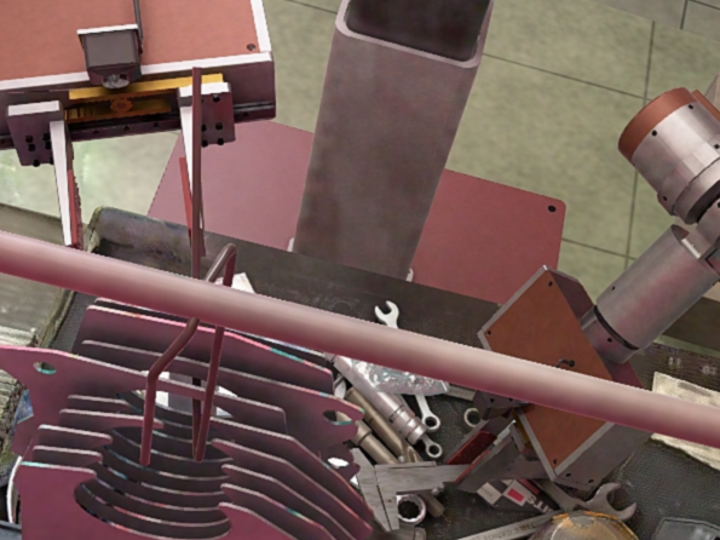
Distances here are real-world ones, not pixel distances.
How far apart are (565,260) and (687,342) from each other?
25.3 centimetres

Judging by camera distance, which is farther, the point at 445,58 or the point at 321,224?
the point at 321,224

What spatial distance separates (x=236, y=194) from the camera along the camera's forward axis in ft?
5.676

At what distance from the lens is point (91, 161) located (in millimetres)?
2116

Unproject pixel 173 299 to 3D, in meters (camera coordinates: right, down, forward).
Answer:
(-0.041, 0.007, 0.269)

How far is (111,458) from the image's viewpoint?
386 mm

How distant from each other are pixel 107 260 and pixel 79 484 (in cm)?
12.1

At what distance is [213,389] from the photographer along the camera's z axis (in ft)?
1.076

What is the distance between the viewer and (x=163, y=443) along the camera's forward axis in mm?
399

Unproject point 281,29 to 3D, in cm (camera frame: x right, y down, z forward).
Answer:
(-15.2, -46.5, 236.1)

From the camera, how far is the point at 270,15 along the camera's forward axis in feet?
7.800

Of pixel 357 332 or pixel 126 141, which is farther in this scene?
pixel 126 141

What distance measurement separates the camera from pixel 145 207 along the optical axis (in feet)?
6.825

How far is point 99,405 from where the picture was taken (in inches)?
13.85

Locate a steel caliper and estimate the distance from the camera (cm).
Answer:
(373, 489), 94.0 cm

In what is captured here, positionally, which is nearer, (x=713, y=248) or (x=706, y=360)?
(x=713, y=248)

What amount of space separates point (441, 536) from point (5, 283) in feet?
1.428

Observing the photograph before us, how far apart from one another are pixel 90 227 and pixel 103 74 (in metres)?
0.548

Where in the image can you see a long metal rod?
(366,344)
